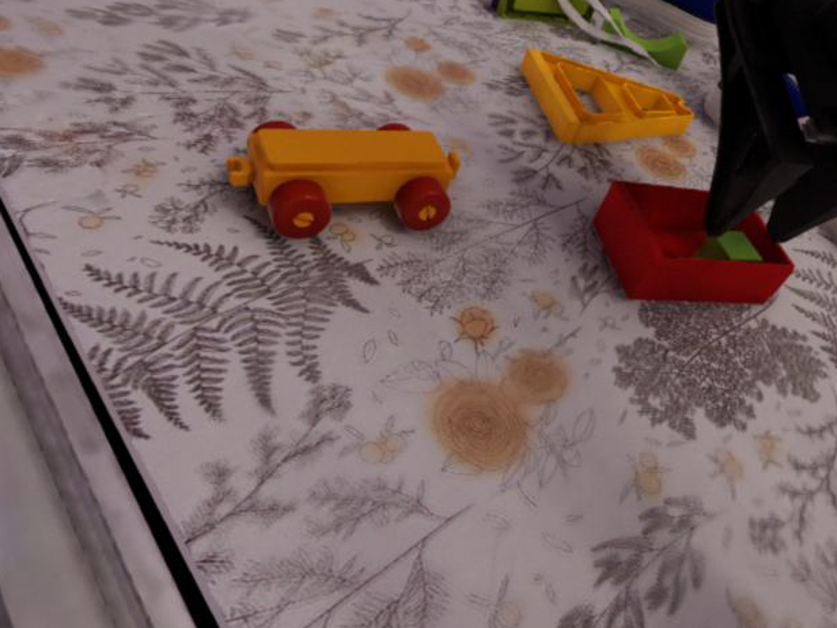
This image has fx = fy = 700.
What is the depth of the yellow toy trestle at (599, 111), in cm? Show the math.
Real size: about 11.2 cm
Endpoints: (532, 90), (669, 134)
Size in pixels = sqrt((669 - 532)^2 + (134 - 90)^2) = 144 px
Distance = focal length * real size / size in pixels = 700 * 11.2 / 144 = 54.4 cm
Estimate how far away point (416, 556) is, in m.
0.25
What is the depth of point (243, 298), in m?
0.30
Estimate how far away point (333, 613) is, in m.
0.23
